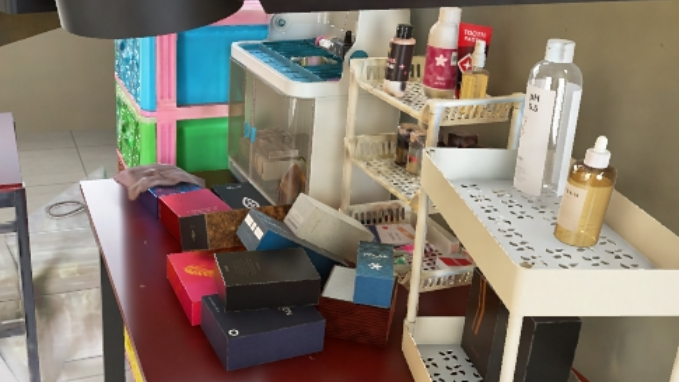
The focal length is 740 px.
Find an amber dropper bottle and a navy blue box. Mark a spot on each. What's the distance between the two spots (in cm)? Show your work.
Amber dropper bottle: at (590, 186), depth ~ 79.6 cm
Navy blue box: at (248, 335), depth ~ 101.9 cm
Gap in the image plane ~ 43.2 cm
Depth gap = 101.9 - 79.6 = 22.3 cm
Straight-line distance = sqrt(gap in the image plane**2 + depth gap**2) = sqrt(43.2**2 + 22.3**2) = 48.6 cm
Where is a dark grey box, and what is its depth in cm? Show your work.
Pixel: (231, 277)
Edges: (214, 283), (318, 276)
Apparent size = sqrt((318 - 214)**2 + (283 - 276)**2) = 104 px
True size ~ 16.0 cm
Distance = focal length * true size / apparent size = 740 * 16.0 / 104 = 113.8 cm
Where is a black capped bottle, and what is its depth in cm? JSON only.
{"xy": [394, 86], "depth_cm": 120.1}
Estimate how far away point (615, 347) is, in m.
1.003
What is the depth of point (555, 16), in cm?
105.7
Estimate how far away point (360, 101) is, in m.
1.384
